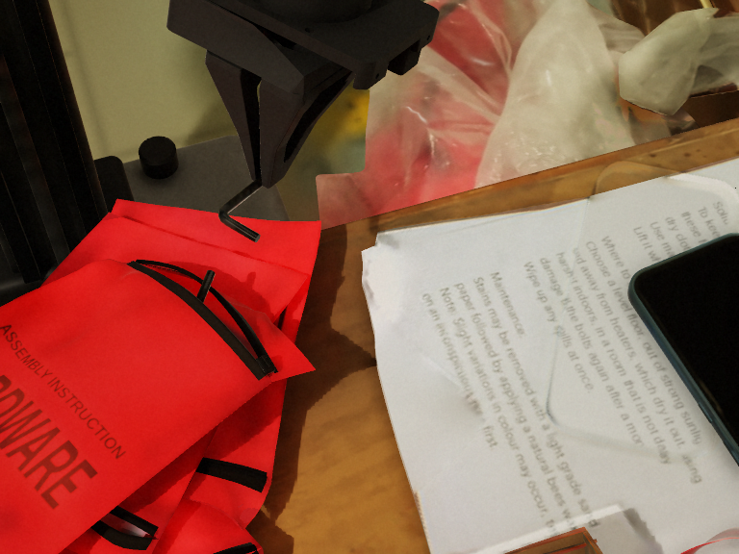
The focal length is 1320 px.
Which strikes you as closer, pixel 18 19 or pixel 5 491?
pixel 5 491

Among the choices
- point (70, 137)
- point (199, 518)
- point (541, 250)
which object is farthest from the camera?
point (70, 137)

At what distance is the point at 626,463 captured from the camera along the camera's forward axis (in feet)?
2.17

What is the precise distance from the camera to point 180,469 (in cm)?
62.1

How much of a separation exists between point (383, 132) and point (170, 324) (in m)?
0.63

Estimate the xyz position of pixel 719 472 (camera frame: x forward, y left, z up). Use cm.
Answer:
(66.1, -17.5, -9.8)

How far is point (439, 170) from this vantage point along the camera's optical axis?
1159mm

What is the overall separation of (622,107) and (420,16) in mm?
679

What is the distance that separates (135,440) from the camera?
0.59 meters

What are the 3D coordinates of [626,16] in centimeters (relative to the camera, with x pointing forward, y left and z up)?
(155.9, -30.3, 30.7)

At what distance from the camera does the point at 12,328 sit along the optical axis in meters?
0.62

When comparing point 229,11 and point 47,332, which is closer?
point 229,11

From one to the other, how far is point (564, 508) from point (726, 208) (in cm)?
20.8

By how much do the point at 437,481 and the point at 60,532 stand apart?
189mm

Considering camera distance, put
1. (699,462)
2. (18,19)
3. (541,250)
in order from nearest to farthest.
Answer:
(699,462) < (541,250) < (18,19)

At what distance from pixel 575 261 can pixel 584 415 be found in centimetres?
9.5

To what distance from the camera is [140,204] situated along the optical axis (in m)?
0.74

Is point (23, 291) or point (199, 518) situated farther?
point (23, 291)

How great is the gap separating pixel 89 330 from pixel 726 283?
1.098ft

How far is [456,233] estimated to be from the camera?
0.74m

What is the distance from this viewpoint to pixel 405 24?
553 mm

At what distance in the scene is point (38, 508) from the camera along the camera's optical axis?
1.886 feet

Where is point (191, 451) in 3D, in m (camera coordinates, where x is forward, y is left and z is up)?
(0.628, 0.085, -0.083)
